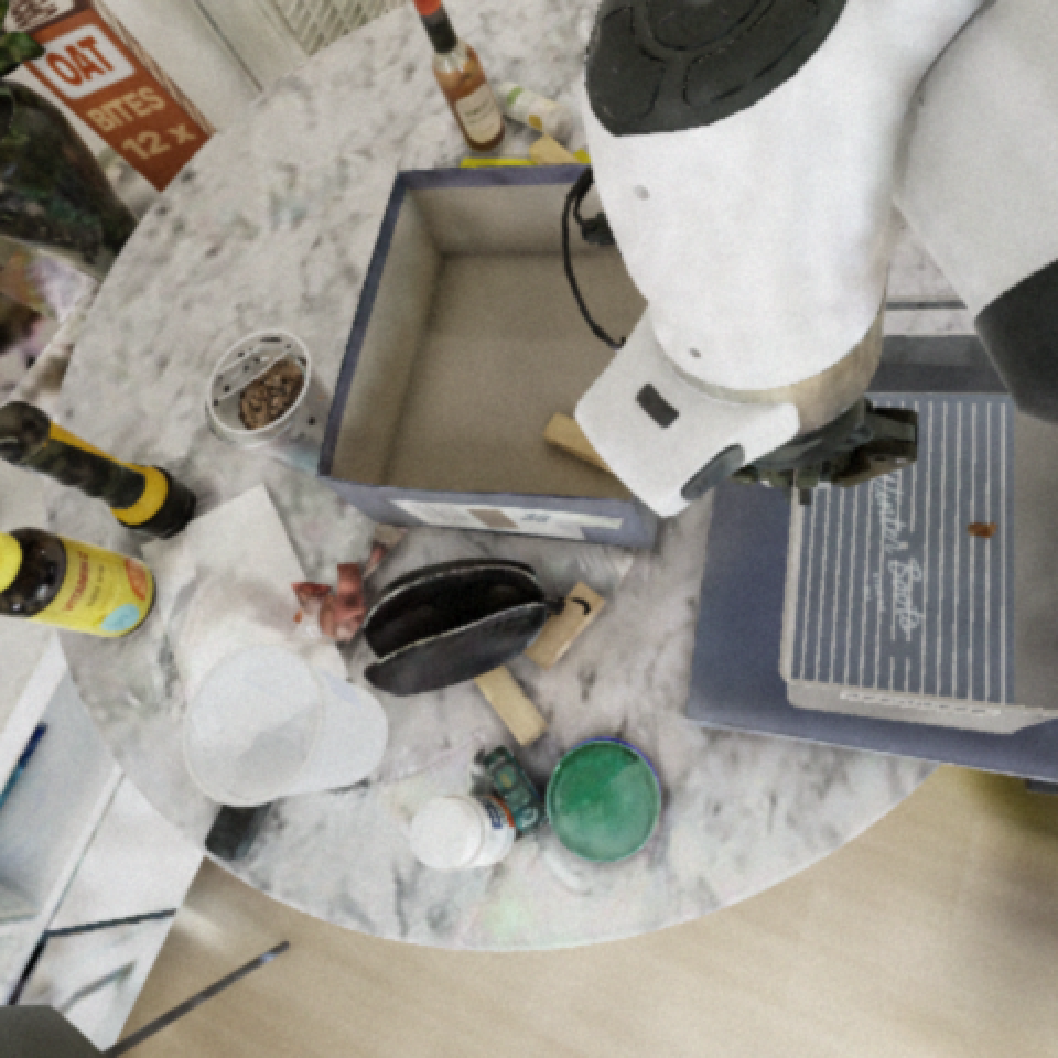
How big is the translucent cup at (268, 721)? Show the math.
Actual span ≈ 15.4 cm
Opposite edges: (181, 741), (374, 698)
Apparent span = √((374 - 181)² + (741 - 698)²) = 198 px
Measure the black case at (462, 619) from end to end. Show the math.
Actual span ≈ 16.3 cm
Opposite edges: (368, 643), (550, 598)
Apparent span = √((550 - 368)² + (643 - 598)²) = 187 px
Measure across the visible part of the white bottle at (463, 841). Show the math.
Actual span ≈ 5.2 cm
Opposite edges: (456, 793), (468, 868)
Apparent span = √((468 - 456)² + (868 - 793)²) = 76 px
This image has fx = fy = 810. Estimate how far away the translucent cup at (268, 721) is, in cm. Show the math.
Distance from the camera = focal length · actual span / apparent span = 810 · 15.4 / 198 = 63.0 cm
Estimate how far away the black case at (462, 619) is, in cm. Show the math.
Distance from the camera = focal length · actual span / apparent span = 810 · 16.3 / 187 = 70.6 cm
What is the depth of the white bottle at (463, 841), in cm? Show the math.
Distance from the camera = focal length · actual span / apparent span = 810 · 5.2 / 76 = 55.4 cm
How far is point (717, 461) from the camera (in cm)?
32.5
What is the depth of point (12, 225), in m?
0.97
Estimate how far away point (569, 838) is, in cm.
63.0
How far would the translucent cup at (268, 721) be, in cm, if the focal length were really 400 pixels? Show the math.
Distance from the camera = focal length · actual span / apparent span = 400 · 15.4 / 198 = 31.1 cm
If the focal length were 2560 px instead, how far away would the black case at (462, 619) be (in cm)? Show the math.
Distance from the camera = focal length · actual span / apparent span = 2560 · 16.3 / 187 = 223.1 cm
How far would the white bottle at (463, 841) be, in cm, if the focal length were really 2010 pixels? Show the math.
Distance from the camera = focal length · actual span / apparent span = 2010 · 5.2 / 76 = 137.5 cm
